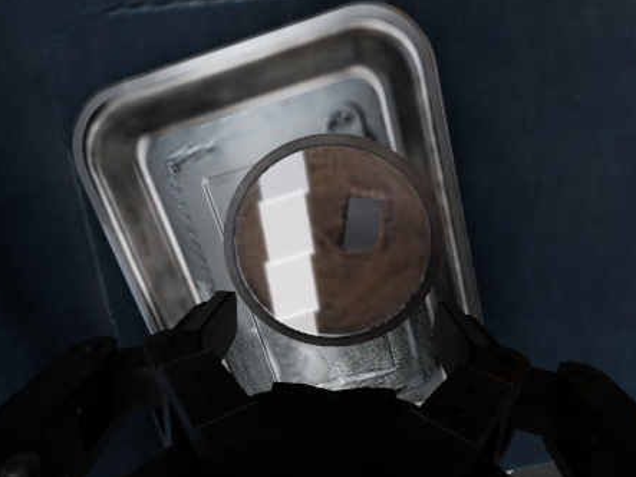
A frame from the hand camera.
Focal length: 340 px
For alignment with the point at (600, 88), what lateral step should the arm take?
[A] 0.135 meters to the left
[B] 0.135 meters to the right
-> B
Forward gap along the tool axis between gripper tips and the point at (46, 40)?
[A] 0.024 meters
[B] 0.052 meters
-> B
In the image from the wrist camera, what shift lines the gripper up on the point at (46, 40)?
[A] 0.151 meters to the left; 0.125 meters down
[B] 0.151 meters to the right; 0.125 meters up
[C] 0.151 meters to the right; 0.125 meters down
[D] 0.151 meters to the left; 0.125 meters up
-> D
In the approach direction, what's the distance between the fingertips and the point at (600, 88)?
[A] 0.026 meters
[B] 0.053 meters
[C] 0.108 meters
[D] 0.218 meters
-> B
In the wrist image, what vertical offset does the point at (600, 88) have from the end effector's pointing axis?
[A] 0.101 meters down
[B] 0.101 meters up
-> B
